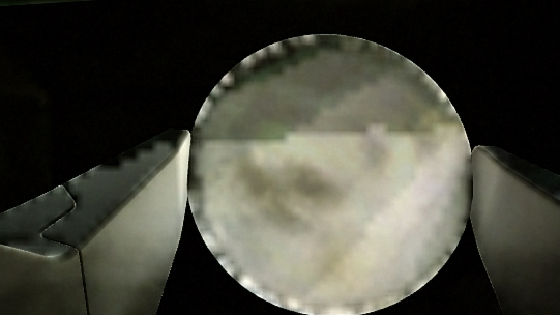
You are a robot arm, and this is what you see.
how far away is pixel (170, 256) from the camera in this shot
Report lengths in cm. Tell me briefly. Along the camera's viewing axis, pixel (170, 256) is 9.7 cm out.
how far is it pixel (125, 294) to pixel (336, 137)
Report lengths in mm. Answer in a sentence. Measured point to point, pixel (125, 294) and pixel (336, 137) are 52 mm apart.
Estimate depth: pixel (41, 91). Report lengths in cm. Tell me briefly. Pixel (41, 91) is at a depth of 15.9 cm.
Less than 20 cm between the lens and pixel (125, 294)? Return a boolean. True
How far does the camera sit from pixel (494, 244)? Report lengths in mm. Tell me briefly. Pixel (494, 244) is at a depth of 99 mm.
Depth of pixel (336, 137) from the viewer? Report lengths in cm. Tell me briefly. From the lens, pixel (336, 137) is about 10.9 cm away.
